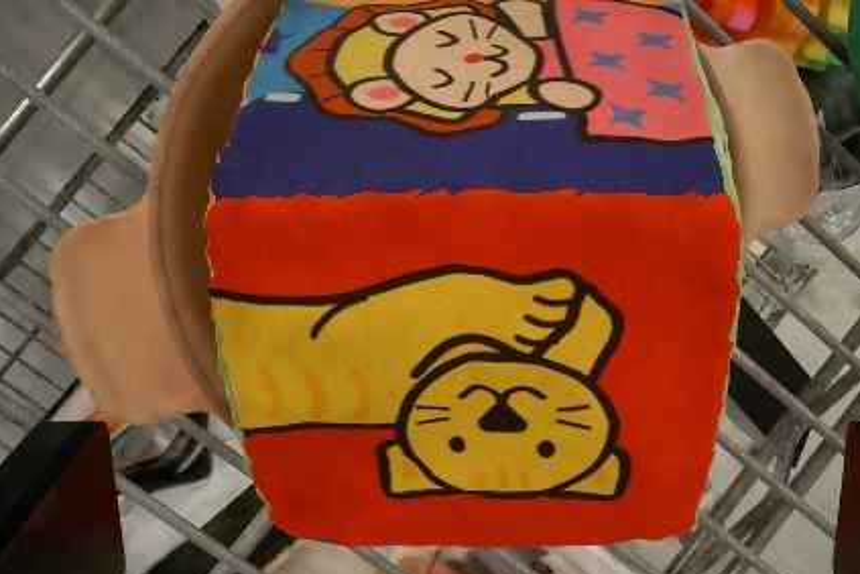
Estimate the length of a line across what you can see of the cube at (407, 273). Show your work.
Actual size: about 7.9 cm
Opposite edges: (211, 273), (742, 273)
Size in the image = 742 - 211 = 531 px
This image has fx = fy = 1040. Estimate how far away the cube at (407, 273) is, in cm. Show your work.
Depth = focal length * actual size / size in the image = 1040 * 7.9 / 531 = 15.5 cm
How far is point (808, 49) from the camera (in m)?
0.699
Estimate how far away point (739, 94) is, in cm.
21.4
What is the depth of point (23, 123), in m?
0.239
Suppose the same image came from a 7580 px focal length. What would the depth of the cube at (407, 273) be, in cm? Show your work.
Depth = focal length * actual size / size in the image = 7580 * 7.9 / 531 = 112.8 cm
